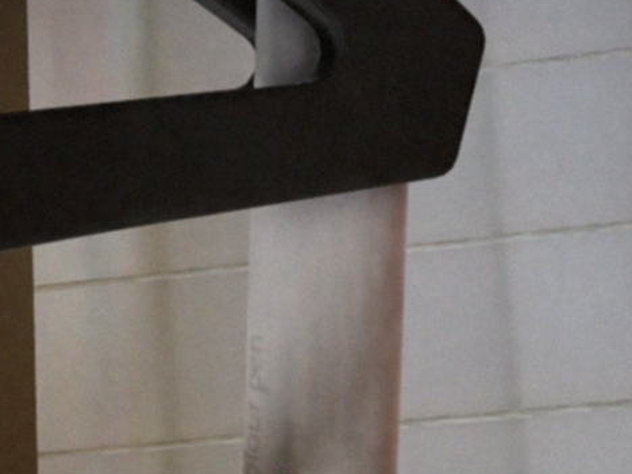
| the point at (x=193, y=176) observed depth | 92 millimetres. |
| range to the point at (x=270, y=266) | 106 millimetres. |
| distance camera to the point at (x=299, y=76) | 104 millimetres. |
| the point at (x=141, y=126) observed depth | 89 millimetres. |
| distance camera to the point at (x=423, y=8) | 100 millimetres. |
